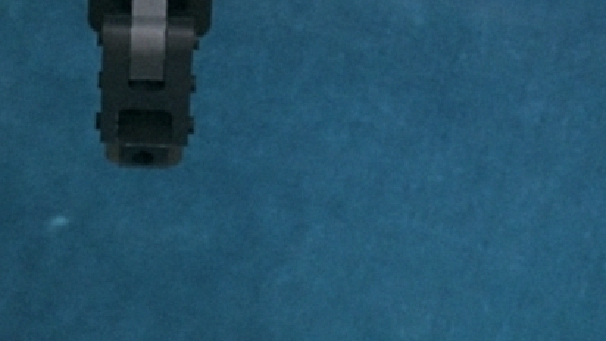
[request] How far away from the viewer does the spot at (208, 205) sit (m)? Reply in plain English.
[reply] Its depth is about 1.85 meters.
[request] Give me the depth of the spot at (467, 33). [m] Reply in plain English.
[reply] I'd estimate 1.88 meters.
[request] At what distance from the camera does the spot at (421, 116) appear (m)? Reply in plain English.
[reply] It's about 1.86 meters away.
[request] Give the depth of the spot at (303, 222) relative to the camera. [m] Reply in plain English.
[reply] 1.84 meters.
[request] Between the spot at (303, 222) and the spot at (553, 175), what's the distance (m)? Reply in plain English.
[reply] I get 0.09 meters.
[request] What distance is the spot at (486, 307) from the camera at (m)? Reply in plain English.
[reply] It's roughly 1.83 meters from the lens.
[request] I'd like the distance from the camera to the spot at (344, 102). [m] Reply in plain English.
[reply] Looks like 1.87 meters.
[request] depth of the spot at (553, 175)
[m] Reply in plain English.
[reply] That's 1.85 meters.
